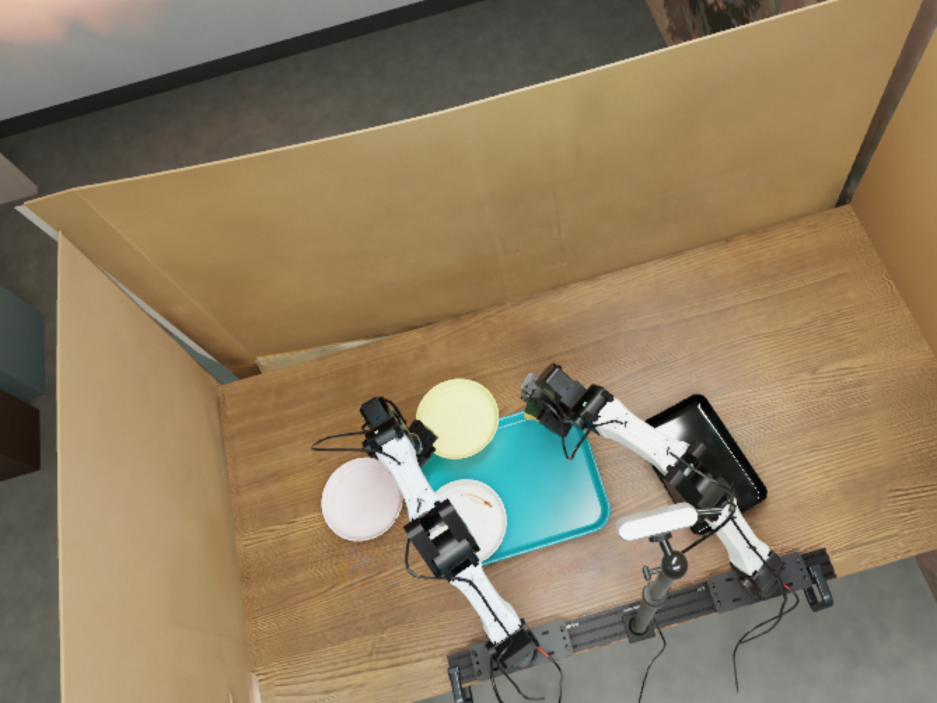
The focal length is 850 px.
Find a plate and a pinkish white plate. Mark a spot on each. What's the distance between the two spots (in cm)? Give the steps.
Plate: pixel (461, 425), depth ≈ 189.0 cm
Pinkish white plate: pixel (363, 510), depth ≈ 189.5 cm
Gap in the image plane ≈ 29.0 cm
Depth gap = 189.5 − 189.0 = 0.5 cm
Distance = √(gap in the image plane² + depth gap²) = √(29.0² + 0.5²) = 29.0 cm
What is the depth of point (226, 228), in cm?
160.2
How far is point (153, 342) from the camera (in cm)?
179.9
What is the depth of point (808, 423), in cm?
186.8
